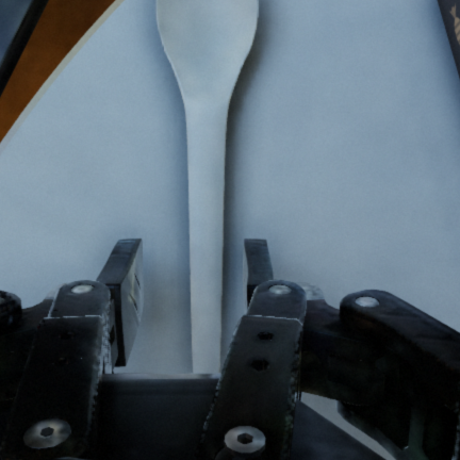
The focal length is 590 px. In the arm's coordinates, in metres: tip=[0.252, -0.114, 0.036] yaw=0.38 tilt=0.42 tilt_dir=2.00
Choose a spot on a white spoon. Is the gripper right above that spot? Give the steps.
White spoon: pixel (226, 0)
Going straight down, the gripper lands at: (193, 268)
Offset right in the image: about 0.010 m
Offset up in the image: about 0.090 m
Image right, in the arm's axes = (cos(yaw), sin(yaw)) = (cos(0.38), sin(0.38)) = (0.929, 0.371)
Image up, in the arm's axes = (-sin(yaw), cos(yaw)) = (-0.371, 0.929)
Move = offset right * image right + offset up * image up = 0.010 * (0.929, 0.371) + 0.090 * (-0.371, 0.929) = (-0.024, 0.087) m
Target = tip + move = (0.252, -0.114) + (-0.024, 0.087) = (0.228, -0.027) m
Length of the move = sqrt((-0.024)^2 + 0.087^2) = 0.090 m
Lined up (within 0.02 m)? 0.090 >= 0.02, so no
